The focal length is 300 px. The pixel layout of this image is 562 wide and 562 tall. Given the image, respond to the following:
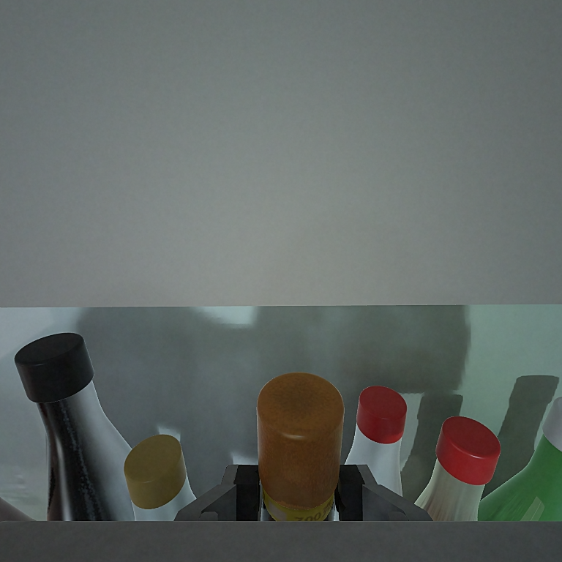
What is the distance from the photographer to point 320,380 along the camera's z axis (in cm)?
11.8

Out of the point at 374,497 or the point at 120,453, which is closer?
the point at 374,497

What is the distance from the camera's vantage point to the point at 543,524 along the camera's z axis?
85 millimetres

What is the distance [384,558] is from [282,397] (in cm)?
5.1

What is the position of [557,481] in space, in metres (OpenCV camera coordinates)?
(0.160, 0.116, 0.173)

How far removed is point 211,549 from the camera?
0.248 ft

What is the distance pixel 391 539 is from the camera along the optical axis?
0.257 feet

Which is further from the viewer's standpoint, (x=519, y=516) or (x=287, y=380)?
(x=519, y=516)

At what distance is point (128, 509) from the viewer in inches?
7.09

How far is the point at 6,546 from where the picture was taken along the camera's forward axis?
0.251 feet

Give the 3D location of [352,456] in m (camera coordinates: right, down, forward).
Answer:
(0.046, 0.113, 0.191)

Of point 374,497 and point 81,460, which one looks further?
point 81,460

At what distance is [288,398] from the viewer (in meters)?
0.109

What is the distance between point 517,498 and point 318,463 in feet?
0.608

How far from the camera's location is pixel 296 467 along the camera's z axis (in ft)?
0.327

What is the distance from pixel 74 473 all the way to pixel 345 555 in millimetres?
159

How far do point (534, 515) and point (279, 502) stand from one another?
0.604ft
